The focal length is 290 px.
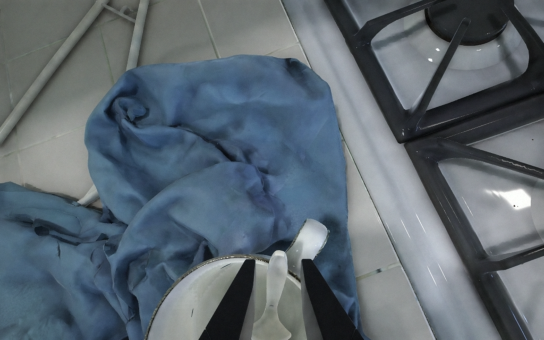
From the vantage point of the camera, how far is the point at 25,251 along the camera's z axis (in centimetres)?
22.0

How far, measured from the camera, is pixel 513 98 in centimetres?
25.7

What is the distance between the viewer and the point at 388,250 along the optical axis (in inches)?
9.30

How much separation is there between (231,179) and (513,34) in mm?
325

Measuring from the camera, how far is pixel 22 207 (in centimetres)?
24.9

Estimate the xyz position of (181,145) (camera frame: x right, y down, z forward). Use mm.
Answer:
(-83, -22, 267)

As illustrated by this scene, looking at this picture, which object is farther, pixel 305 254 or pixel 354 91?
pixel 354 91

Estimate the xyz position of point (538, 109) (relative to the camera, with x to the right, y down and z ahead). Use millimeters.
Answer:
(230, -52, 252)

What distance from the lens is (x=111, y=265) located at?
0.198m

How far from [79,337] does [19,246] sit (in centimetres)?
8.8

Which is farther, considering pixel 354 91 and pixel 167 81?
pixel 354 91

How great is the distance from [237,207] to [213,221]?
0.019 meters

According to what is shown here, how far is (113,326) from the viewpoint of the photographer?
0.206 m

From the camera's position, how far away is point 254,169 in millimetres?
226

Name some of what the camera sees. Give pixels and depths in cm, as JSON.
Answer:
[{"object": "stove grate", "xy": [507, 315], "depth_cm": 21.6}]

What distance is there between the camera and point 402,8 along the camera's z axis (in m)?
0.269

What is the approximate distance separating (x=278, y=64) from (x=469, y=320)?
0.843 ft

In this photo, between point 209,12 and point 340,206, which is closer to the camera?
point 340,206
